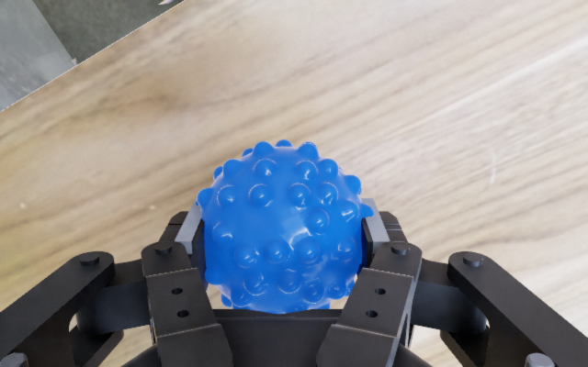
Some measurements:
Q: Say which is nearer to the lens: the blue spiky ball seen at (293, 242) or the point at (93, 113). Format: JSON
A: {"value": "blue spiky ball seen at (293, 242)"}
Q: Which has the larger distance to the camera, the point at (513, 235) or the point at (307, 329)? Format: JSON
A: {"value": "point at (513, 235)"}
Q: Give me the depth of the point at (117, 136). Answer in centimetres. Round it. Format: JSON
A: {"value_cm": 24}
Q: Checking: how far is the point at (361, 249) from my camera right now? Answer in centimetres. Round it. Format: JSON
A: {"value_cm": 16}
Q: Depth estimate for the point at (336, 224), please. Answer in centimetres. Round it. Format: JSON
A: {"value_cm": 15}
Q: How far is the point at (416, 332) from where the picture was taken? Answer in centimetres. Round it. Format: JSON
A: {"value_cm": 28}
